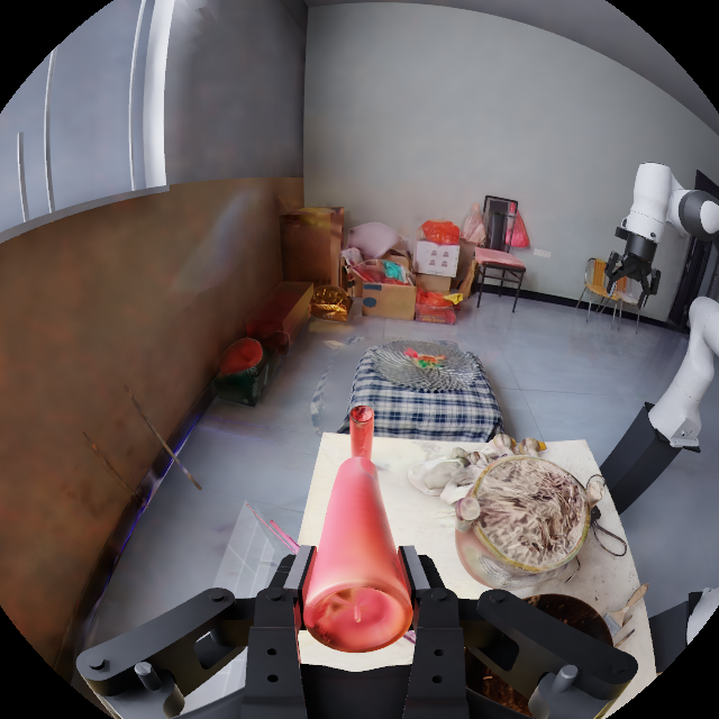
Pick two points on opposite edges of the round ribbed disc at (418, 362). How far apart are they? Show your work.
True size ≈ 48.0 cm
Endpoints: (371, 355), (479, 373)
Size in the image = √((479 - 371)² + (373 - 355)²) = 109 px
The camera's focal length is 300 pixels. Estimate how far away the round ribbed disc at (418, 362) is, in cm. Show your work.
Distance from the camera = focal length · true size / size in the image = 300 · 48.0 / 109 = 132.1 cm
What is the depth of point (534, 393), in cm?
148.6
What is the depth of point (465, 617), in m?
0.065
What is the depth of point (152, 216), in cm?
80.9
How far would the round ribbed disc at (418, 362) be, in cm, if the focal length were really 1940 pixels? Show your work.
Distance from the camera = focal length · true size / size in the image = 1940 · 48.0 / 109 = 854.3 cm
